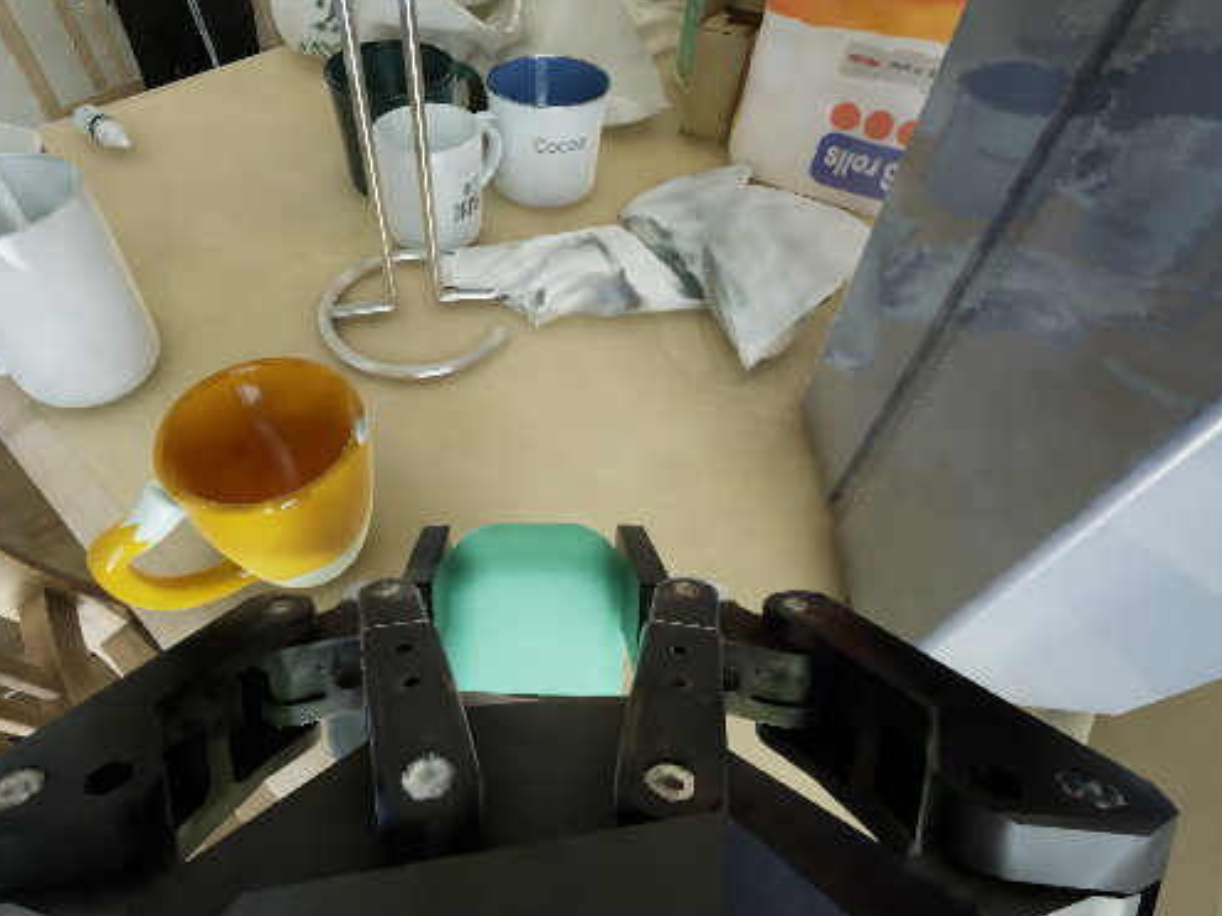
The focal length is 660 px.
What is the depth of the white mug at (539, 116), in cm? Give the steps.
Actual size ≈ 12.6 cm
Edges: (524, 204), (551, 54)
Apparent size = √((551 − 524)² + (204 − 54)²) = 152 px
Depth = focal length × actual size / apparent size = 660 × 12.6 / 152 = 54.7 cm
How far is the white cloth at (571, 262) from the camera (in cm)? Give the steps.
Actual size ≈ 5.7 cm
Edges: (568, 232), (576, 311)
Apparent size = √((576 − 568)² + (311 − 232)²) = 79 px
Depth = focal length × actual size / apparent size = 660 × 5.7 / 79 = 47.6 cm
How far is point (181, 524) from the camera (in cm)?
35.5
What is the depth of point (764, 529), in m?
0.358
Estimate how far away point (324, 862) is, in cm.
6.9
